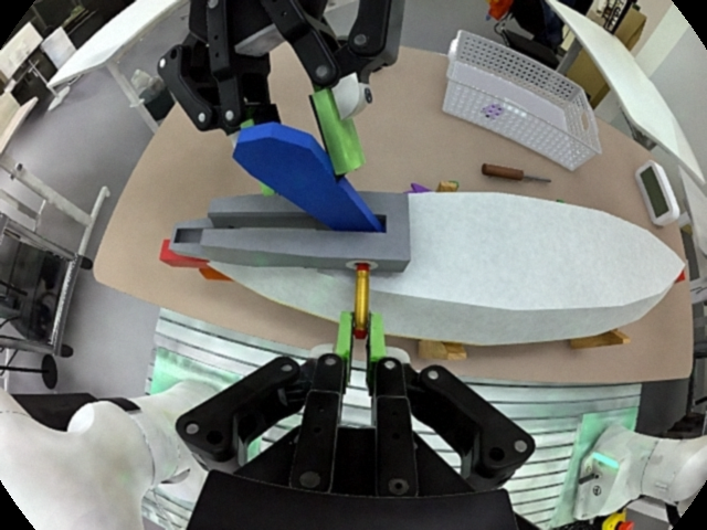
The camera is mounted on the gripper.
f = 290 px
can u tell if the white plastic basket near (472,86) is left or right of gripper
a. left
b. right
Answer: b
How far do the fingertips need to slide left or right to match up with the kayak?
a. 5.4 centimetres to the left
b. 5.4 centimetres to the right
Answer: b
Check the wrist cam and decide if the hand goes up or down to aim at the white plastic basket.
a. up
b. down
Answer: a
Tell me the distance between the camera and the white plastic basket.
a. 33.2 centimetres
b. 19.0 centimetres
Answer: a
